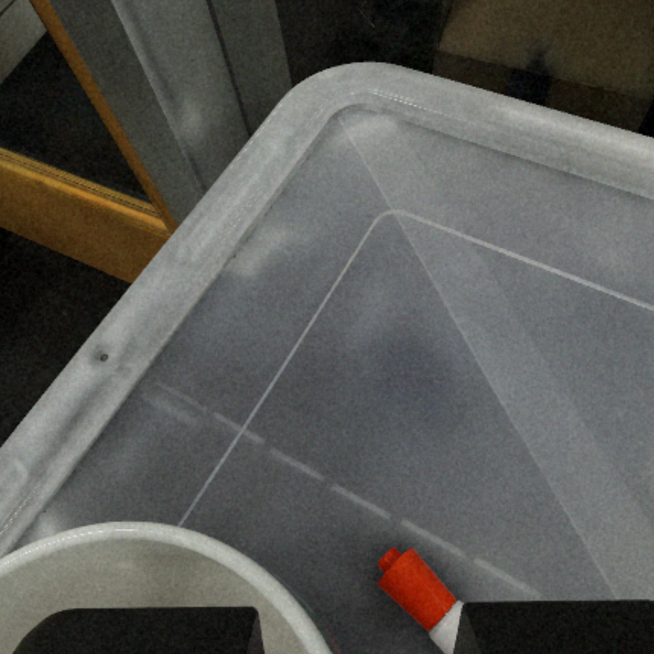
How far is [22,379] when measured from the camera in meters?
0.977

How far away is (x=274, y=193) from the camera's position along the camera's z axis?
0.289m

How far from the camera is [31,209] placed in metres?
0.948

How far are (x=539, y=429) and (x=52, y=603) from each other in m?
0.189

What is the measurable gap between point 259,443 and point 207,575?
2.64 inches

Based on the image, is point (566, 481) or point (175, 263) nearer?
point (566, 481)

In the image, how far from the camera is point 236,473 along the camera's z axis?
8.95 inches

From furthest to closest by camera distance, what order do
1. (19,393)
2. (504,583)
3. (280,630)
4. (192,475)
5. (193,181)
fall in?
(19,393)
(193,181)
(192,475)
(504,583)
(280,630)

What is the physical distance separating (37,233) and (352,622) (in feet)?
3.505

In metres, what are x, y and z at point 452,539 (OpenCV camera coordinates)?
(0.050, 0.084, 0.207)

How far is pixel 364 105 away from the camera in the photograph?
31.4 cm

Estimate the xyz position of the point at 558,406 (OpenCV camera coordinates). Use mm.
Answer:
(99, 35, 227)

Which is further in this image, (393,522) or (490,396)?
(490,396)

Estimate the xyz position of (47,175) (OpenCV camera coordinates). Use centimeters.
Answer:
(-41.9, -22.5, 83.5)

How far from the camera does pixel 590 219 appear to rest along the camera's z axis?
0.263 meters

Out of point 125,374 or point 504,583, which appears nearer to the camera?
point 504,583

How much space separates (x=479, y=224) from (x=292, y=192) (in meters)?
0.098

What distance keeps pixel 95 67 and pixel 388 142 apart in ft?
0.639

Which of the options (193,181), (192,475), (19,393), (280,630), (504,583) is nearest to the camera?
(280,630)

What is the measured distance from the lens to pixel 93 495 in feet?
0.739

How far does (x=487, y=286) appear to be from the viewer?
0.255m

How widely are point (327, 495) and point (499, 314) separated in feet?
0.372

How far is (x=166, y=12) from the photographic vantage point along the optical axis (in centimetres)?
33.0
